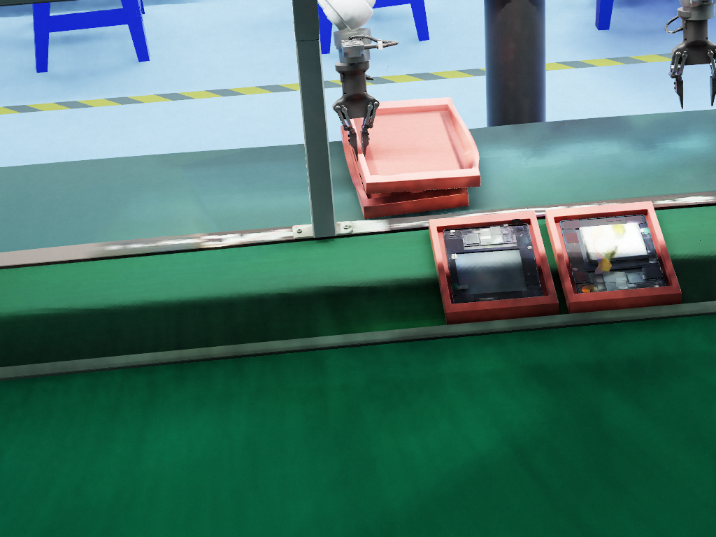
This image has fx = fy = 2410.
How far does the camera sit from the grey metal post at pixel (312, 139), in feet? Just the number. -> 15.2
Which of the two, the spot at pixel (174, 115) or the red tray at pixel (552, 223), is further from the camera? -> spot at pixel (174, 115)
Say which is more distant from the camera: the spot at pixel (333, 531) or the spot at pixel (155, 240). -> spot at pixel (155, 240)
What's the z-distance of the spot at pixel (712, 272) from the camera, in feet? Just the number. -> 15.0
